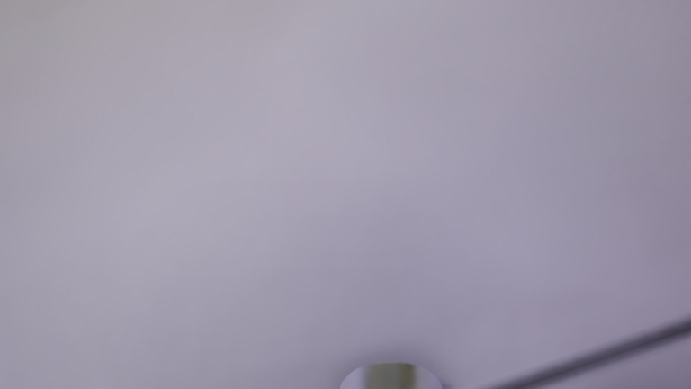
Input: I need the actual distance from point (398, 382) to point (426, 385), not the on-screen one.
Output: Measured point to point, point (398, 382) and point (426, 385) are 0.5 centimetres apart.
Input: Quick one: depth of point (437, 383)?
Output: The depth of point (437, 383) is 10.1 centimetres.
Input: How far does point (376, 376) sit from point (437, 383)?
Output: The real-world distance between point (437, 383) and point (376, 376) is approximately 1.0 centimetres.
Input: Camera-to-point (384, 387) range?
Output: The depth at point (384, 387) is 9.6 centimetres.
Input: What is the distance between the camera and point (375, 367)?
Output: Along the camera's viewing axis, point (375, 367) is 9.9 centimetres out.
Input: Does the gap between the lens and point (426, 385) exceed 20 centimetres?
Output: nope
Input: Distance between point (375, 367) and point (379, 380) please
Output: From point (375, 367) to point (379, 380) it is 0.2 centimetres.
